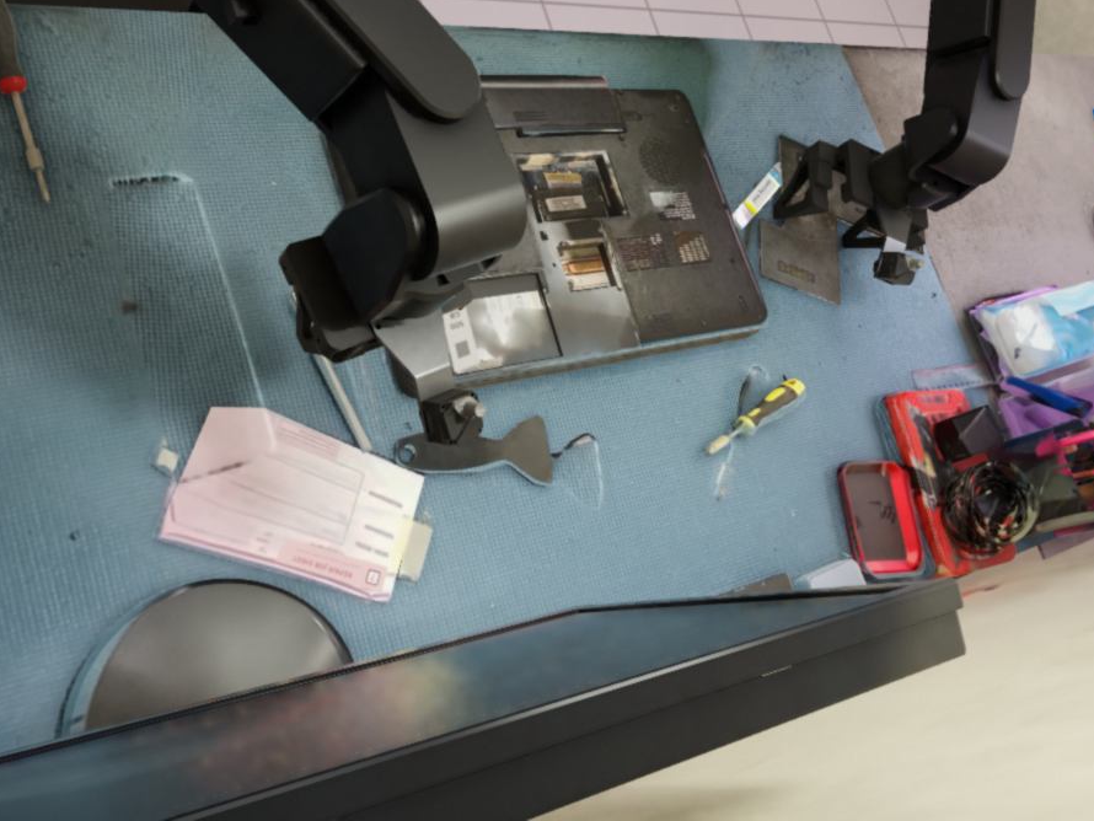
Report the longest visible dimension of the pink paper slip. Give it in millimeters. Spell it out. one hundred seventy-eight millimetres
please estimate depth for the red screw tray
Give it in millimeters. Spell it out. nine hundred eighty-four millimetres
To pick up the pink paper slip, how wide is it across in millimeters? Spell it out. one hundred two millimetres
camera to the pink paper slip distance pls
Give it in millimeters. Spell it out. seven hundred five millimetres
